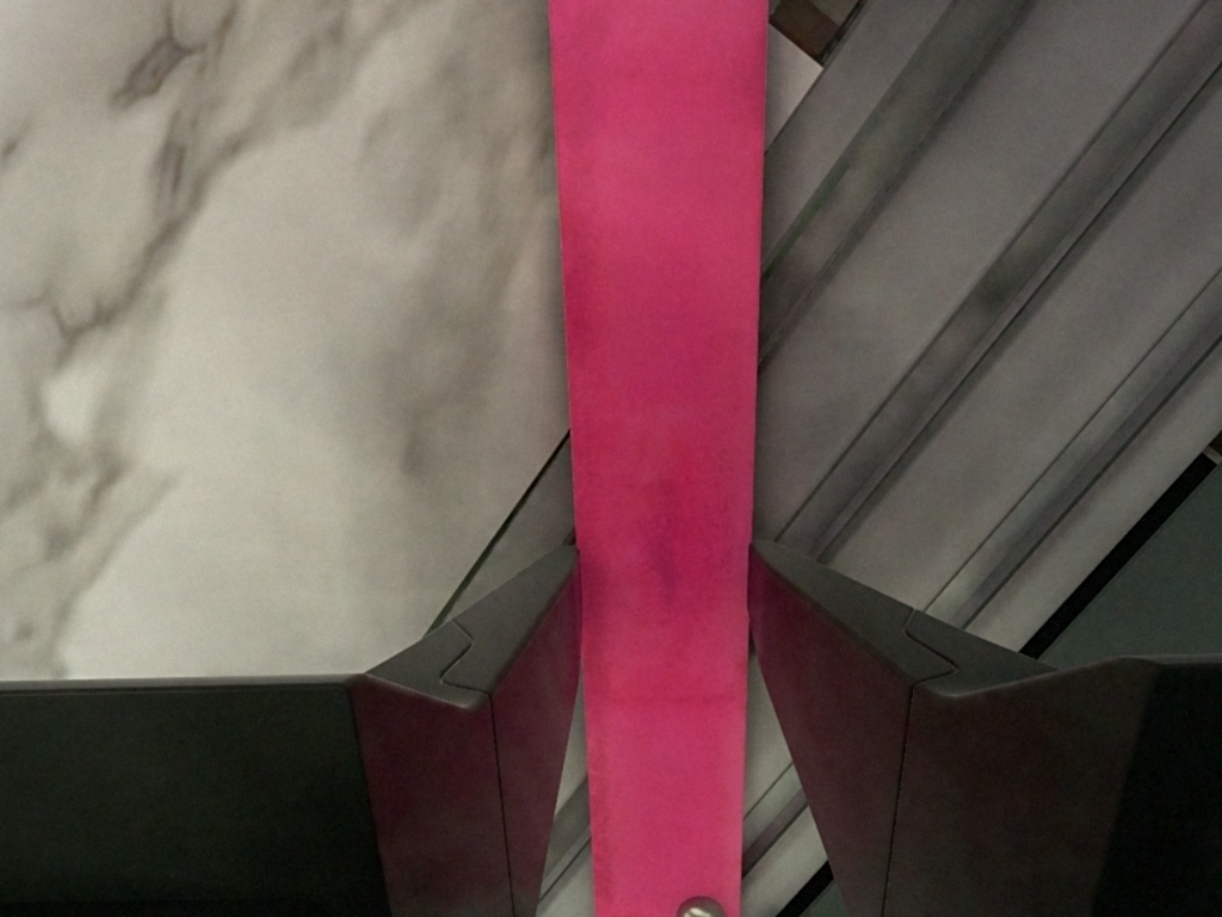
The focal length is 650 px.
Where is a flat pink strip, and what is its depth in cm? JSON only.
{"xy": [680, 332], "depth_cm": 9.5}
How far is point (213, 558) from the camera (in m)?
0.112
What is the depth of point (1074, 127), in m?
0.099
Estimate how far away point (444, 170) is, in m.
0.098
